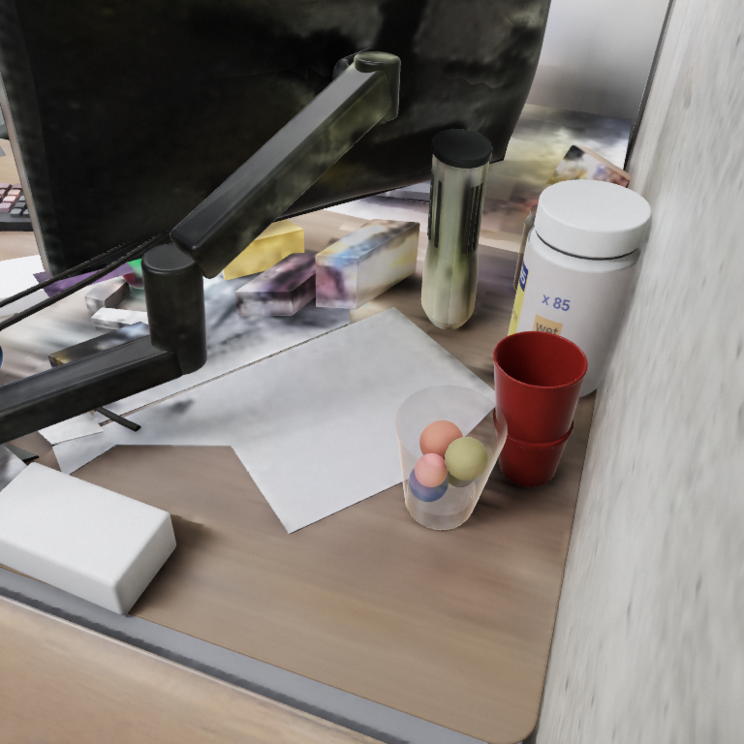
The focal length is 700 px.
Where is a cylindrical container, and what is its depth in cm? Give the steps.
Location: (455, 194)
Edge pixels: (441, 328), (464, 129)
Size in the image = √((464 − 441)² + (328 − 129)²) = 200 px
Actual size ≈ 22.5 cm
Distance = focal length × actual size ÷ size in the image = 700 × 22.5 ÷ 200 = 78.8 cm
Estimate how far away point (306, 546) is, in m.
0.597
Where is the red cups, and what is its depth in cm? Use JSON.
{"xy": [539, 419], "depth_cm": 59.4}
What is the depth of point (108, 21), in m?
0.551
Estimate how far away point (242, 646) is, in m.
0.525
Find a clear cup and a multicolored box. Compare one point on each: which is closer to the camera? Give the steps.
Clear cup: pixel (450, 498), depth ≈ 57.4 cm
Multicolored box: pixel (342, 276), depth ≈ 84.5 cm
Compare the depths: 57.4 < 84.5
Answer: clear cup
